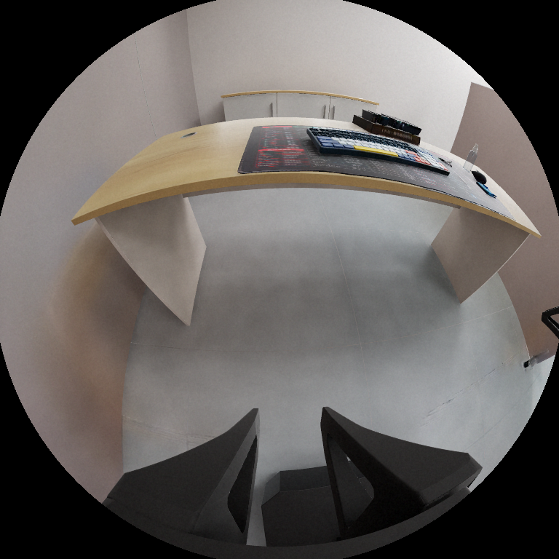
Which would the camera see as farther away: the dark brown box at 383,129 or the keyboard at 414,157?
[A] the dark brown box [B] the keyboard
A
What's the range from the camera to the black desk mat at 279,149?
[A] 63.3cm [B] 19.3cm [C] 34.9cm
C
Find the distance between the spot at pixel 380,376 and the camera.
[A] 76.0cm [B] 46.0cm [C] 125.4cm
A
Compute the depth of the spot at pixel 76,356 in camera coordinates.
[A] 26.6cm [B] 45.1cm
B
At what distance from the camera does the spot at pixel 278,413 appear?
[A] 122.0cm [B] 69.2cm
B
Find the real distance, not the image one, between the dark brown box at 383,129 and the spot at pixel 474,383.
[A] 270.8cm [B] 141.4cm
B
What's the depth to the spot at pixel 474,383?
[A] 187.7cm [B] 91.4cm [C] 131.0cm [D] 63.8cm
D
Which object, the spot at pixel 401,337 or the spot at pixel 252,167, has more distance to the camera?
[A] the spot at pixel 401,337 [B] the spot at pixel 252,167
A
